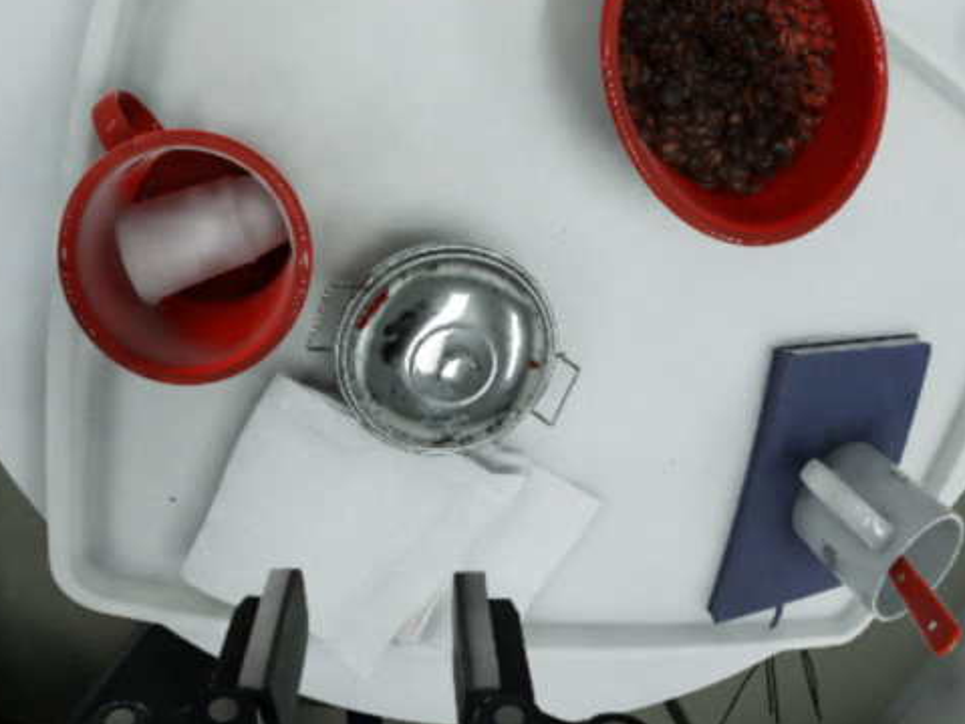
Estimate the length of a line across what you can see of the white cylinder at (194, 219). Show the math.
Actual span ~ 3.8 cm
Edges: (181, 189), (218, 274)
Span in pixels = sqrt((218 - 181)**2 + (274 - 189)**2) = 93 px
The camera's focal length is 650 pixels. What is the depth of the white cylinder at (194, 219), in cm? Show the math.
Depth = focal length * actual span / span in pixels = 650 * 3.8 / 93 = 26.6 cm
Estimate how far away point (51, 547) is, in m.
0.306
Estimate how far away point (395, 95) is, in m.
0.277
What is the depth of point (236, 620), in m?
0.127
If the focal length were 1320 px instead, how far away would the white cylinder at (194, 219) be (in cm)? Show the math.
Depth = focal length * actual span / span in pixels = 1320 * 3.8 / 93 = 53.9 cm
